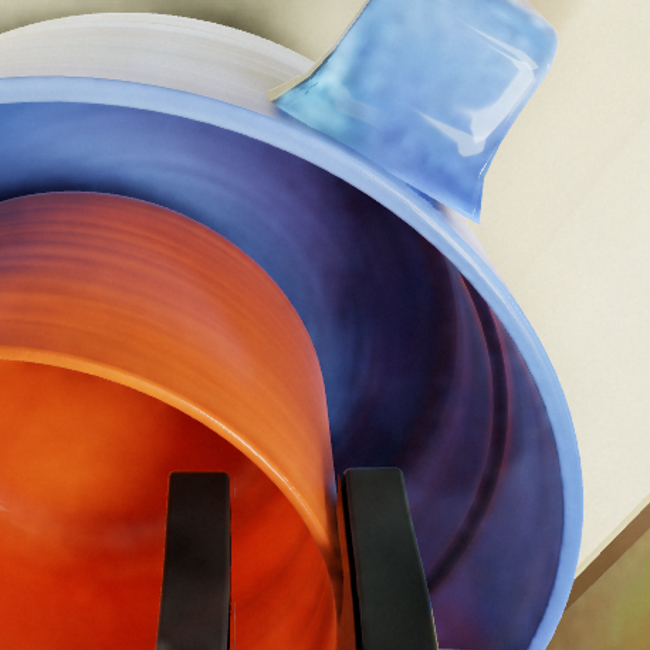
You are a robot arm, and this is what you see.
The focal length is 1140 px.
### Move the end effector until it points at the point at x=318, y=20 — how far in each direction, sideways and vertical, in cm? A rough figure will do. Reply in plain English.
Translate 1 cm to the right and 5 cm up.

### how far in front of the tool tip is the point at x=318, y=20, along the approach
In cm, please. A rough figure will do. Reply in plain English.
About 5 cm along the axis.

